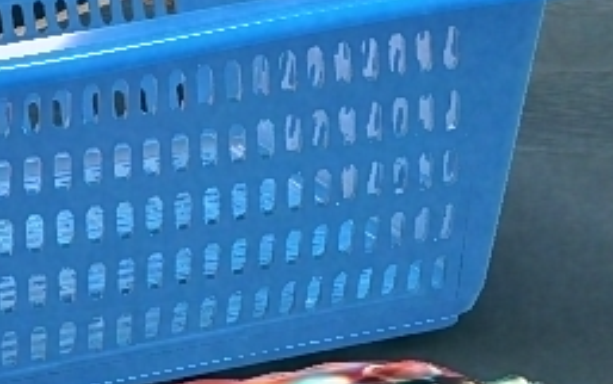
- I want to know how far the point at x=313, y=163 is from the camera.
[a] 3383 mm [b] 639 mm [c] 1114 mm [d] 1941 mm
- b
- How far away from the viewer does the point at x=101, y=134 sit?
[a] 351 mm [b] 611 mm [c] 201 mm
- b
- Judging from the image, how far is the point at x=230, y=110 from the point at x=239, y=332?
[a] 68 mm [b] 33 mm [c] 47 mm [d] 97 mm
- a
